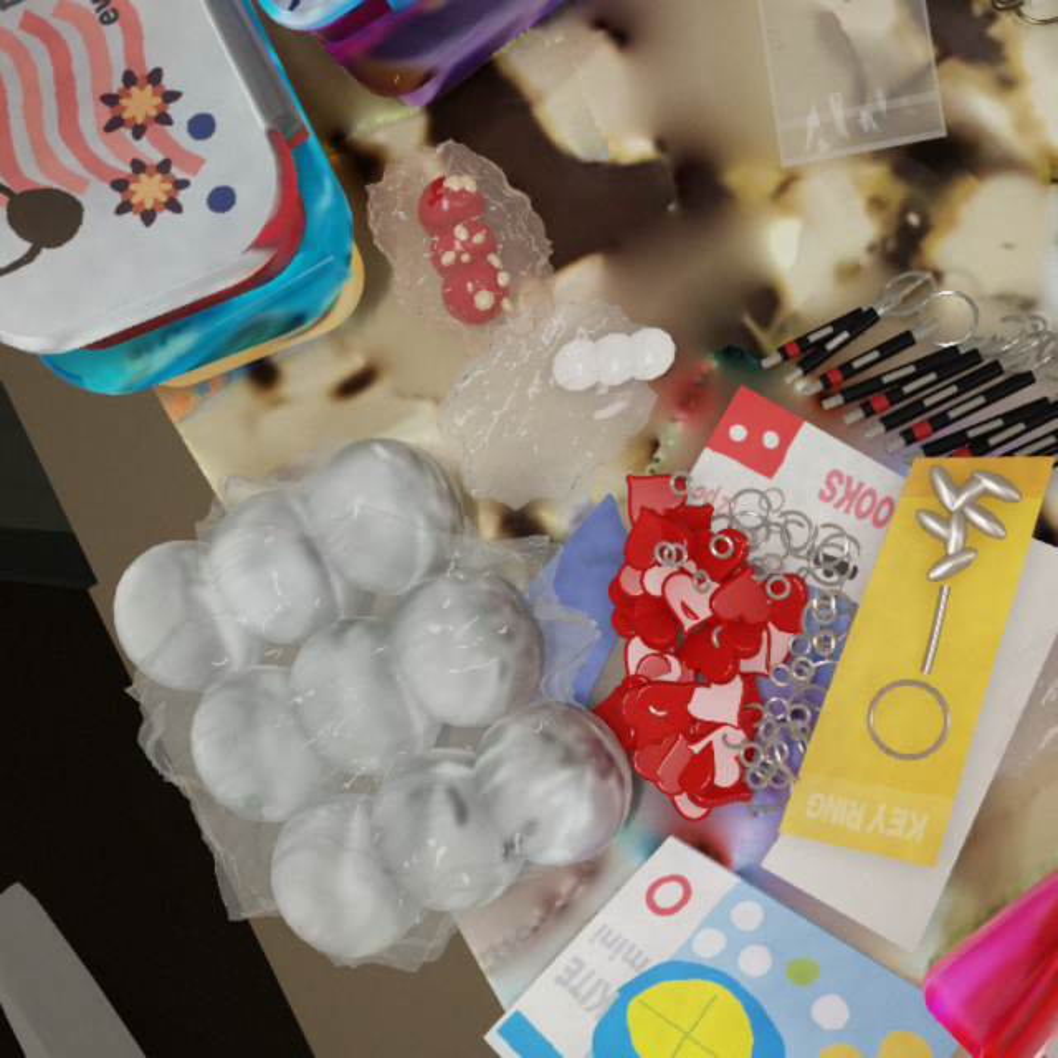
Comparing the real dimensions of the yellow keychain card @ (911, 769) and the clear bag @ (521, 414), the bigger is the yellow keychain card.
From where the picture was taken, the clear plastic bag @ (468, 266) is about 58.1 centimetres away.
For the clear plastic bag @ (468, 266), the width is 6.5 centimetres.
The width of the yellow keychain card @ (911, 769) is 5.5 centimetres.
The estimated width of the clear bag @ (521, 414) is 6.5 centimetres.
From the lens, the clear bag @ (521, 414) is about 59.4 centimetres away.
The range from the camera to the yellow keychain card @ (911, 769) is 55.3 centimetres.
